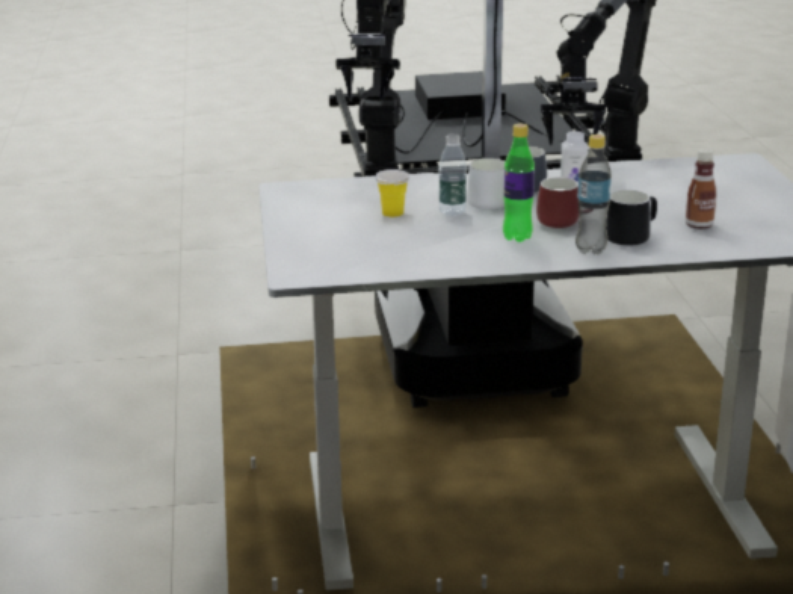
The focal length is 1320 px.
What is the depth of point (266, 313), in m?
4.201
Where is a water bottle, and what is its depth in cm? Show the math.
Pixel: (456, 195)
Opposite edges: (452, 134), (452, 214)
Apparent size = 214 - 134 = 80 px
Physical size ≈ 17.6 cm
Depth = focal length × physical size / apparent size = 1320 × 17.6 / 80 = 290.4 cm
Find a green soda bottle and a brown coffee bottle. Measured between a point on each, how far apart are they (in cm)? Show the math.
Green soda bottle: pixel (524, 167), depth ≈ 265.2 cm
Brown coffee bottle: pixel (698, 213), depth ≈ 273.6 cm
Offset in the image plane ≈ 38.5 cm
Depth offset = 273.6 - 265.2 = 8.4 cm
Total distance = √(offset in the image plane² + depth offset²) = √(38.5² + 8.4²) = 39.4 cm
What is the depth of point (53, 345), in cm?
405.8
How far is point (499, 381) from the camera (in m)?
3.530
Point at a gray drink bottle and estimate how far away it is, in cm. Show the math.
Pixel: (595, 176)
Opposite edges: (591, 250), (596, 148)
Apparent size = √((596 - 591)² + (250 - 148)²) = 102 px
Physical size ≈ 20.8 cm
Depth = focal length × physical size / apparent size = 1320 × 20.8 / 102 = 269.2 cm
